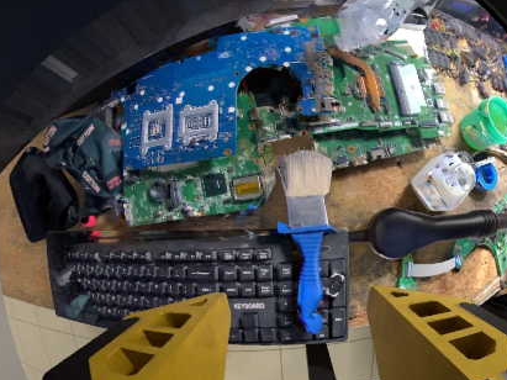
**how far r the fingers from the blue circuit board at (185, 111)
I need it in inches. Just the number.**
10.1

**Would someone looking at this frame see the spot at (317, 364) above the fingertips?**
no

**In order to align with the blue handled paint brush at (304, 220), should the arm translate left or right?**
right

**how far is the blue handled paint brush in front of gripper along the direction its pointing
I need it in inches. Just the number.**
6.6

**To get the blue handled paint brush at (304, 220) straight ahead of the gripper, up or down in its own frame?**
down

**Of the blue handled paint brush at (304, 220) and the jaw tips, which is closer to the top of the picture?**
the blue handled paint brush at (304, 220)

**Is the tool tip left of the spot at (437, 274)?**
yes

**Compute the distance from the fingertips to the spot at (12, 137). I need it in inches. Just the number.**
16.1

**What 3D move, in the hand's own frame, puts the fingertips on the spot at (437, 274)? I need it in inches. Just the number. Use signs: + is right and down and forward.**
[7.3, 4.6, 5.9]

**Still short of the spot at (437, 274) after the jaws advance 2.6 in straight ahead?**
yes

